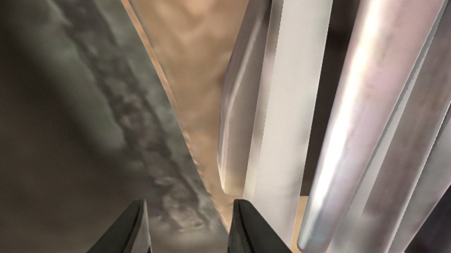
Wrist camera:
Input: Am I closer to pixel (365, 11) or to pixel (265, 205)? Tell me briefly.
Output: The answer is pixel (265, 205).
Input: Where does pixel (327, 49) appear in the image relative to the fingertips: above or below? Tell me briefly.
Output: Pixel (327, 49) appears above the fingertips in the image.
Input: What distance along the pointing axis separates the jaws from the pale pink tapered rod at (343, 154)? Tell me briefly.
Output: 33 mm more.
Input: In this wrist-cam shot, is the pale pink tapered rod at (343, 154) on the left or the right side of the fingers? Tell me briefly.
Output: Right!
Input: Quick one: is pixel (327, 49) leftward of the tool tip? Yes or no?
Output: no
